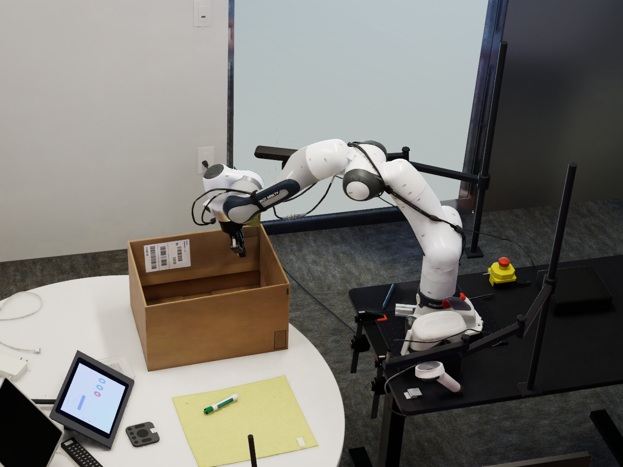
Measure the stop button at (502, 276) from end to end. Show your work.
Actual span ≈ 9.9 cm
Edges: (494, 262), (509, 288)
Span in pixels = √((509 − 494)² + (288 − 262)²) = 30 px
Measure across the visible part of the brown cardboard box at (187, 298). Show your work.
Actual span ≈ 52.5 cm
Edges: (131, 307), (289, 282)
Span in pixels = √((289 − 131)² + (307 − 282)²) = 160 px
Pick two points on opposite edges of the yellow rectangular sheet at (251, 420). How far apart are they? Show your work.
Actual span ≈ 36.6 cm
Edges: (184, 434), (302, 411)
Span in pixels = √((302 − 184)² + (434 − 411)²) = 120 px
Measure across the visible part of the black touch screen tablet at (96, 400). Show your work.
Actual span ≈ 20.4 cm
Edges: (61, 386), (124, 412)
Span in pixels = √((124 − 61)² + (412 − 386)²) = 68 px
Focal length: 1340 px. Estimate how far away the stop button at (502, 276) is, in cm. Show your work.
Distance from the camera = focal length × actual span / span in pixels = 1340 × 9.9 / 30 = 442.2 cm
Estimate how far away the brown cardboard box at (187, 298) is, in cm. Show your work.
Distance from the camera = focal length × actual span / span in pixels = 1340 × 52.5 / 160 = 439.7 cm
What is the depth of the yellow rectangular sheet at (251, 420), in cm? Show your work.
Distance from the camera = focal length × actual span / span in pixels = 1340 × 36.6 / 120 = 408.7 cm
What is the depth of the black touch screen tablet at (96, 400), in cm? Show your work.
Distance from the camera = focal length × actual span / span in pixels = 1340 × 20.4 / 68 = 402.0 cm
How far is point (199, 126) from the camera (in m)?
5.663
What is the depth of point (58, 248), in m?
5.846
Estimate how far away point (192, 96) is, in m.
5.572
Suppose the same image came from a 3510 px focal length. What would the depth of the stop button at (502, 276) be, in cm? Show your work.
Distance from the camera = focal length × actual span / span in pixels = 3510 × 9.9 / 30 = 1158.3 cm
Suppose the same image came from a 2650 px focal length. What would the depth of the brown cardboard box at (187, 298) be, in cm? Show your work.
Distance from the camera = focal length × actual span / span in pixels = 2650 × 52.5 / 160 = 869.5 cm
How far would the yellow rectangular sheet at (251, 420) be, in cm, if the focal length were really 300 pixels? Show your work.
Distance from the camera = focal length × actual span / span in pixels = 300 × 36.6 / 120 = 91.5 cm
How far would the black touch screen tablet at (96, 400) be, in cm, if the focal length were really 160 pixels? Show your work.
Distance from the camera = focal length × actual span / span in pixels = 160 × 20.4 / 68 = 48.0 cm
